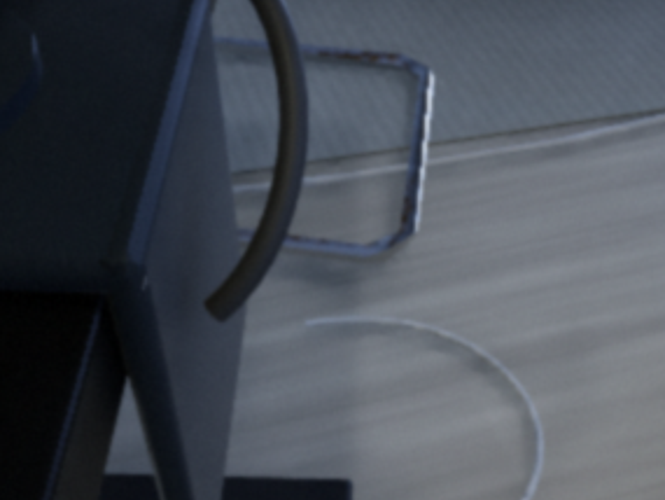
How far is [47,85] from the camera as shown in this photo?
0.155 metres

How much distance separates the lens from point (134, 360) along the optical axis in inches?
5.47

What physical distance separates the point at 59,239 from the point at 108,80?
3.6 cm

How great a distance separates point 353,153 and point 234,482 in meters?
0.606

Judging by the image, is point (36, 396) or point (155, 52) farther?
point (155, 52)

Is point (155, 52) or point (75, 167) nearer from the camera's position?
point (75, 167)

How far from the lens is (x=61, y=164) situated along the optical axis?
141mm

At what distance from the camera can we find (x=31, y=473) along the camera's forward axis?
11.5 centimetres

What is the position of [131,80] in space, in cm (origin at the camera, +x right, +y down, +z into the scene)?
(-3.0, -2.6, 15.5)

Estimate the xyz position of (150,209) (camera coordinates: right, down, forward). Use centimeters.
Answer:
(-2.4, -0.5, 13.5)

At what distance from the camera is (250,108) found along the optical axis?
1449 millimetres

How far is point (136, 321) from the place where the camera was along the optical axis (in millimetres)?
133

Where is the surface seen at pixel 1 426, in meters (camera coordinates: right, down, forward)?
(-0.039, 0.021, 0.120)

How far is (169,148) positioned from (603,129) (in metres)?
1.319

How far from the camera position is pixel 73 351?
0.129 meters

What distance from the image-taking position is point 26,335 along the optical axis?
0.429 feet

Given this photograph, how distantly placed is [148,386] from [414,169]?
1185 millimetres

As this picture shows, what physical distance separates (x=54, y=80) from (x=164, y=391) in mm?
51

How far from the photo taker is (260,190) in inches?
51.71

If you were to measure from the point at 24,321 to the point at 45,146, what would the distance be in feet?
0.086
